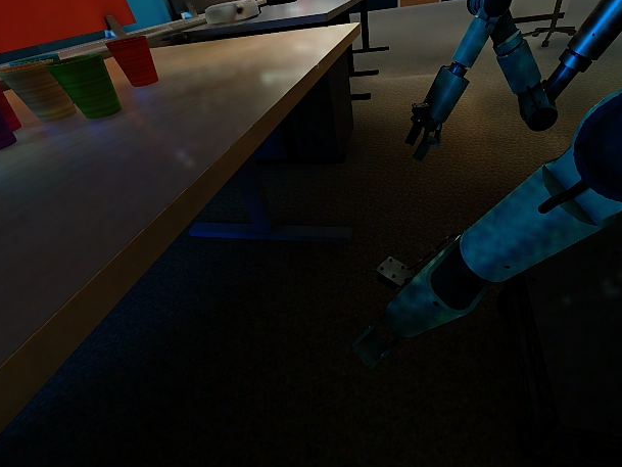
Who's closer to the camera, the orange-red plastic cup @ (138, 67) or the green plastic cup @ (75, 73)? That's the green plastic cup.
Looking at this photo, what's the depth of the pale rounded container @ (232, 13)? 1.453 m or so.
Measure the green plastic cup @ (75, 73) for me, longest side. It measures roughly 0.106 m.
